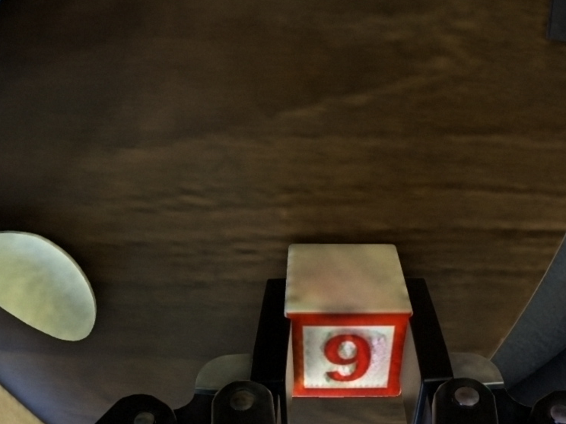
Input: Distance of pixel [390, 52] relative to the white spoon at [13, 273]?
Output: 0.130 metres
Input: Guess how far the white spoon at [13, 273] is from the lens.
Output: 0.145 metres
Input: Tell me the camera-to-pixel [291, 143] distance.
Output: 0.124 metres
